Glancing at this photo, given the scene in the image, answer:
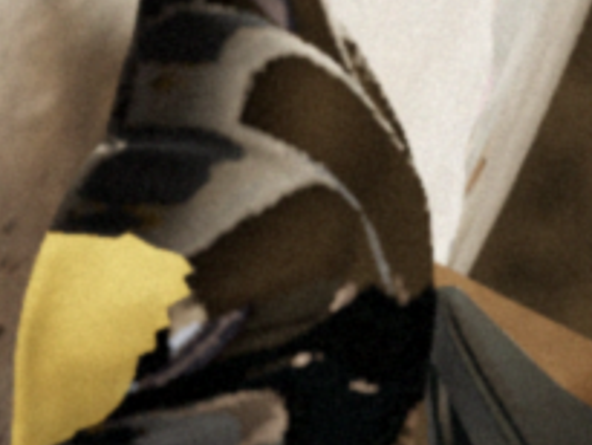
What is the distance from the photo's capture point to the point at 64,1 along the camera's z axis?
0.331ft

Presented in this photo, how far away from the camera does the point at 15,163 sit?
11.3cm

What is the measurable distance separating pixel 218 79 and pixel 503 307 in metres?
0.256

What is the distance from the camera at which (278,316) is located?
4.1 centimetres

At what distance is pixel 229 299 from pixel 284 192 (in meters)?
0.012

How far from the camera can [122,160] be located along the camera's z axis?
45mm

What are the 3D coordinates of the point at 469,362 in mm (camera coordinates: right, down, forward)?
(21, 17, 72)

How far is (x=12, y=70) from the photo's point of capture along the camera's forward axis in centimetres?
10.0

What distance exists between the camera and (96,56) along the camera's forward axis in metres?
0.116

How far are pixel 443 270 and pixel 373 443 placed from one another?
23.3cm

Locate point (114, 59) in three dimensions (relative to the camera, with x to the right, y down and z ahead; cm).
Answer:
(-3.8, -3.3, 12.1)

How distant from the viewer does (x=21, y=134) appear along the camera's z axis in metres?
0.110

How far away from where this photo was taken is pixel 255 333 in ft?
0.128

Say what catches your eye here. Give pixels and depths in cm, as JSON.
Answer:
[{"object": "shiny black ornament", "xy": [255, 284], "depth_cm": 4.0}]
